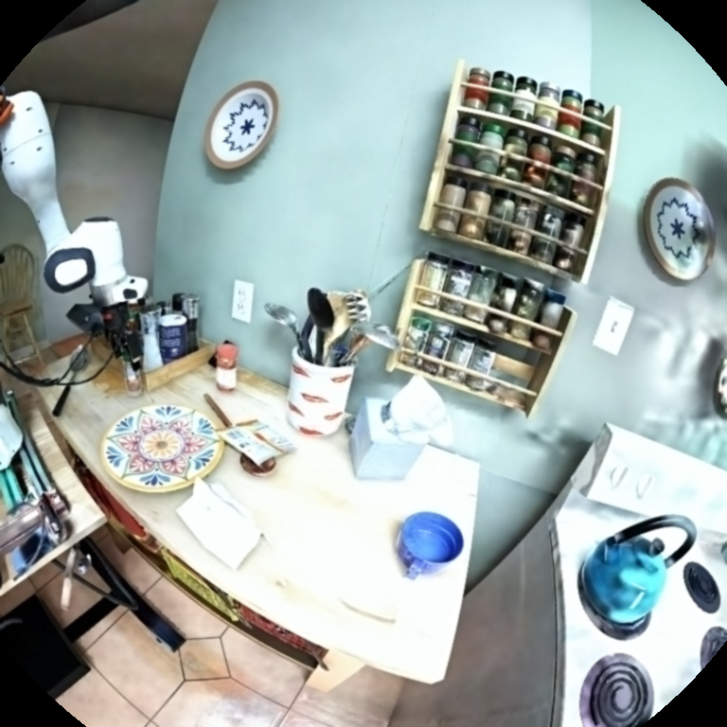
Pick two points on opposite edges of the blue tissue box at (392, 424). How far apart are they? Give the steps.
Real span: about 15.1 cm
Edge pixels: (381, 398), (411, 468)
Span in the image = sqrt((411 - 381)^2 + (468 - 398)^2) = 76 px
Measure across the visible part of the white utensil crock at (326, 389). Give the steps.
Real span: about 12.9 cm
Edge pixels: (289, 386), (348, 392)
Span in the image = sqrt((348 - 289)^2 + (392 - 386)^2) = 59 px
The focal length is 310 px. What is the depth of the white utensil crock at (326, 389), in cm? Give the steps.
Distance from the camera = focal length * real span / span in the image = 310 * 12.9 / 59 = 67.8 cm
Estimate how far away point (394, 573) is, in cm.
41.6
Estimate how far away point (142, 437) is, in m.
0.53
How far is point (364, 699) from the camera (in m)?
0.68
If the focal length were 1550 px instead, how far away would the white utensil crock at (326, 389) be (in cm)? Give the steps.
Distance from the camera = focal length * real span / span in the image = 1550 * 12.9 / 59 = 338.9 cm
